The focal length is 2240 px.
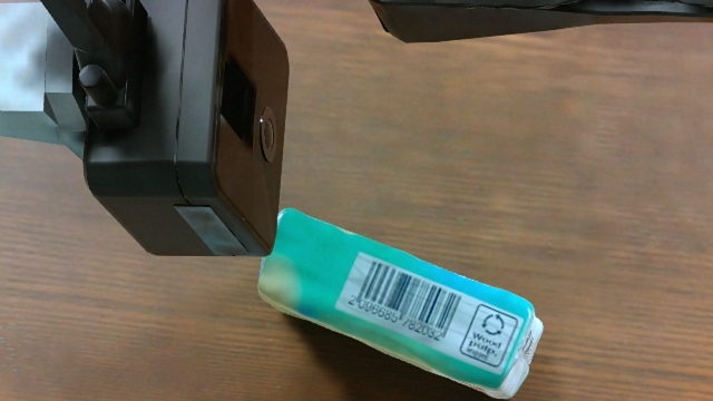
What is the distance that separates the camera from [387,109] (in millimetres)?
666

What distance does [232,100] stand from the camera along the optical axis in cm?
42.2

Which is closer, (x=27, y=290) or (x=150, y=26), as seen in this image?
(x=150, y=26)

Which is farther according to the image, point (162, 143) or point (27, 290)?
point (27, 290)

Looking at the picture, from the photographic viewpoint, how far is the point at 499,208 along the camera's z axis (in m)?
0.652

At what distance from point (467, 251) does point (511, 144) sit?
0.037 meters

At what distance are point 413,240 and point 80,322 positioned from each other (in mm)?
98

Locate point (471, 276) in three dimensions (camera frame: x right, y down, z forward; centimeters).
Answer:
(3.3, 2.2, 64.3)

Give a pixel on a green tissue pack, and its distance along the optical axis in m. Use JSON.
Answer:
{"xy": [313, 261], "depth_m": 0.588}

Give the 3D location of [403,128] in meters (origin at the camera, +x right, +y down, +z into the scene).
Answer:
(0.014, -0.021, 0.664)

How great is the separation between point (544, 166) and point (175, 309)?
11.6 centimetres

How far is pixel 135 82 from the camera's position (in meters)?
0.375

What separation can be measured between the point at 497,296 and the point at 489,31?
16.1cm

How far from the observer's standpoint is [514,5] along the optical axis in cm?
41.8

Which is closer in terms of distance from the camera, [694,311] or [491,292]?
[491,292]

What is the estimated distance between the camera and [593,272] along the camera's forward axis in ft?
2.111

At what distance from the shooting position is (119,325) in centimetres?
63.5

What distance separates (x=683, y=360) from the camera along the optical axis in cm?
63.2
